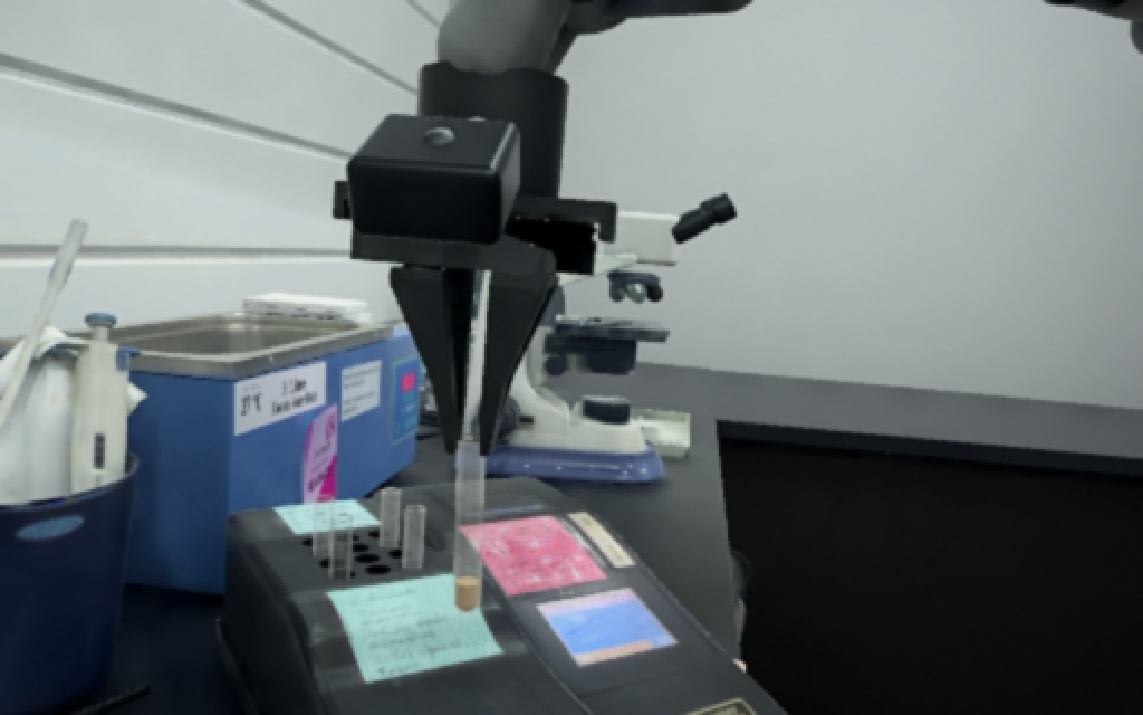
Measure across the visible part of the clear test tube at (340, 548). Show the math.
Real size: about 3.6 cm
Edge pixels: (339, 580), (342, 514)
Size in the image = sqrt((342 - 339)^2 + (580 - 514)^2) = 66 px
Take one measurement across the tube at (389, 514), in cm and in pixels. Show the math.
Real size: about 3.7 cm
Edge pixels: (389, 487), (389, 547)
Size in the image = 547 - 487 = 60 px
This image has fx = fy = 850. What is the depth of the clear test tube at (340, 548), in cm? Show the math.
Distance = focal length * real size / size in the image = 850 * 3.6 / 66 = 46.4 cm
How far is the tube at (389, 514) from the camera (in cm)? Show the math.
Distance = focal length * real size / size in the image = 850 * 3.7 / 60 = 52.4 cm
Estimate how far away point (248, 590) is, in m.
0.504
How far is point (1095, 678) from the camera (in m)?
1.538
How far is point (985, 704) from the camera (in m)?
1.564
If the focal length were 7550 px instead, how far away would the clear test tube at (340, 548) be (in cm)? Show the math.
Distance = focal length * real size / size in the image = 7550 * 3.6 / 66 = 411.8 cm
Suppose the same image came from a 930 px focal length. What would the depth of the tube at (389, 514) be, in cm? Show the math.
Distance = focal length * real size / size in the image = 930 * 3.7 / 60 = 57.4 cm
